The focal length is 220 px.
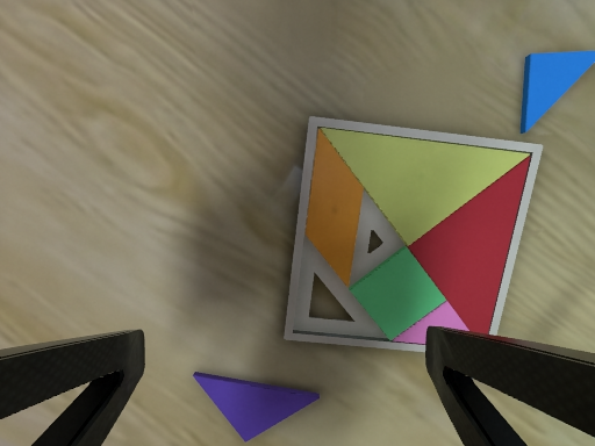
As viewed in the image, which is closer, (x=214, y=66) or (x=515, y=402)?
(x=214, y=66)

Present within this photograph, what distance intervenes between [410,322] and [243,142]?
0.142 m

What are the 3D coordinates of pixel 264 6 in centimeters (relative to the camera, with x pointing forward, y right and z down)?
(11.3, -1.7, -11.3)

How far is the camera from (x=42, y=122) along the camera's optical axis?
11.8 cm

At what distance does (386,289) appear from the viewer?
12.5cm

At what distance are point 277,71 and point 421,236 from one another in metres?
0.120

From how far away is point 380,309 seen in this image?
4.99 inches

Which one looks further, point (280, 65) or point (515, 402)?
point (515, 402)

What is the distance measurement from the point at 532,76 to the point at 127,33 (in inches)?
8.49

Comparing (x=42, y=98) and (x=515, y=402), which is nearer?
(x=42, y=98)

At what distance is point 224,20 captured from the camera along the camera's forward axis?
0.113 m

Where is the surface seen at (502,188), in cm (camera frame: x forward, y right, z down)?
(11.9, 11.3, -1.9)

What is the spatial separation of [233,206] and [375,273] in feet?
0.298

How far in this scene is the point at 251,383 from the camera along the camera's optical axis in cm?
13.6

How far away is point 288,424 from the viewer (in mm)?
142

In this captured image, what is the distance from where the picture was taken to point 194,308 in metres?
0.132

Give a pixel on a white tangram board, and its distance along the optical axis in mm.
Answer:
(370,218), 124 mm

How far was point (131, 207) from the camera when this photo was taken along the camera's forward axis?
0.407ft
